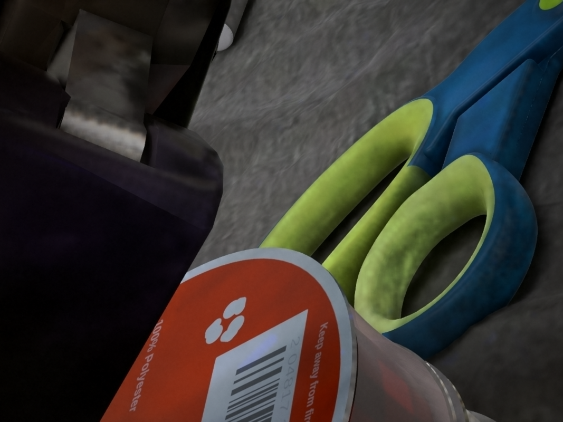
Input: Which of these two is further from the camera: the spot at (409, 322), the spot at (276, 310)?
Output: spot at (409, 322)
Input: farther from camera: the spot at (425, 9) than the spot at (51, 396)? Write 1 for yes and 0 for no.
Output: 1
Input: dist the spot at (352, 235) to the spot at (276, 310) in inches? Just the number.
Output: 4.6
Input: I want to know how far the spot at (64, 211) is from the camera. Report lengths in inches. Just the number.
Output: 7.9
